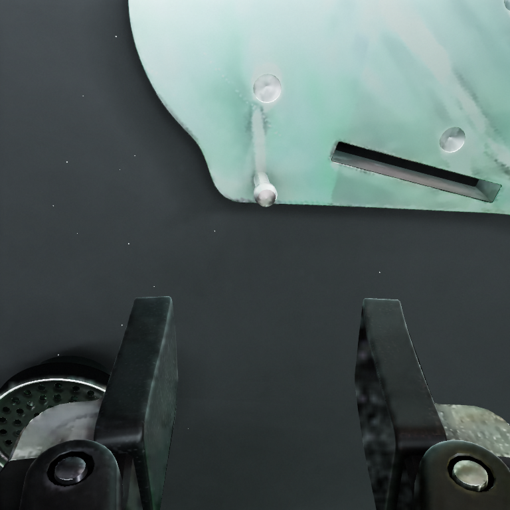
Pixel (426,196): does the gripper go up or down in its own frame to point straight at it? Down
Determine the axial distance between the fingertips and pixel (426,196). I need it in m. About 0.194 m
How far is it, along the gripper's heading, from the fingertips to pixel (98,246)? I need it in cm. About 19.9 cm
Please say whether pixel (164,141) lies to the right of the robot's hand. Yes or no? No
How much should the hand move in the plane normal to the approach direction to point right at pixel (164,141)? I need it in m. Left: 0.049 m, down: 0.026 m
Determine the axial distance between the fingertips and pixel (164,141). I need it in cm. About 20.3 cm
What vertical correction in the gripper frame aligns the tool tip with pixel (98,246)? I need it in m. Down: 0.086 m
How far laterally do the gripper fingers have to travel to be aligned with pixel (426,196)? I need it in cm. Right: 8.9 cm
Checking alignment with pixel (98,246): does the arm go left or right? Left
